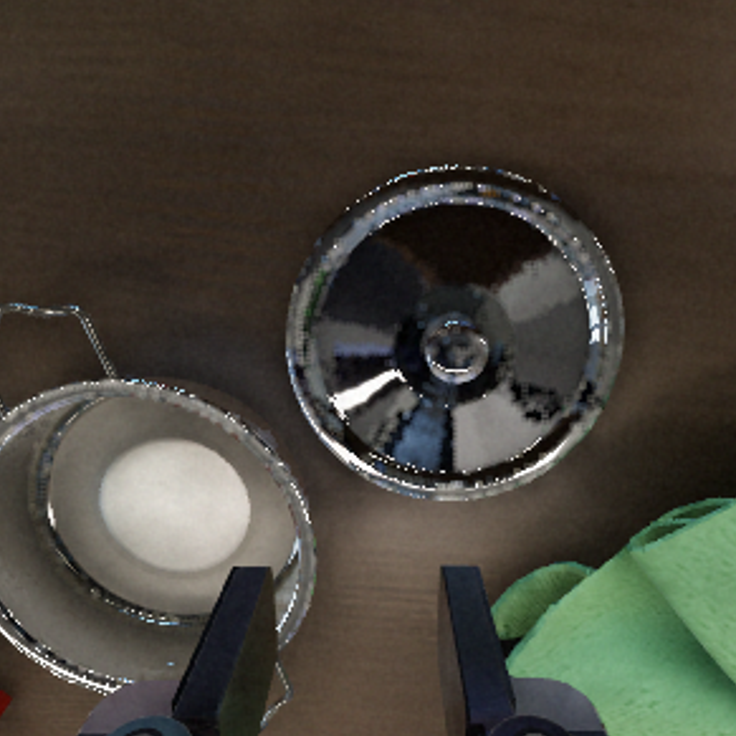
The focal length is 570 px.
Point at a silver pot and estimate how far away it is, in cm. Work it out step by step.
Position in the image: (127, 471)
Endpoints: (32, 659), (195, 381)
Size in pixels = sqrt((195 - 32)**2 + (659 - 381)**2) = 322 px
Real size ~ 9.5 cm
Depth = focal length * real size / size in pixels = 570 * 9.5 / 322 = 16.8 cm
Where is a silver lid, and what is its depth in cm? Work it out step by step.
Position in the image: (416, 375)
Endpoints: (334, 454), (576, 212)
Size in pixels = sqrt((576 - 334)**2 + (454 - 212)**2) = 342 px
Real size ~ 9.8 cm
Depth = focal length * real size / size in pixels = 570 * 9.8 / 342 = 16.3 cm
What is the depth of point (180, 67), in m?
0.150
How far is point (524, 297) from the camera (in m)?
0.162
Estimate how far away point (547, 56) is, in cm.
14.8
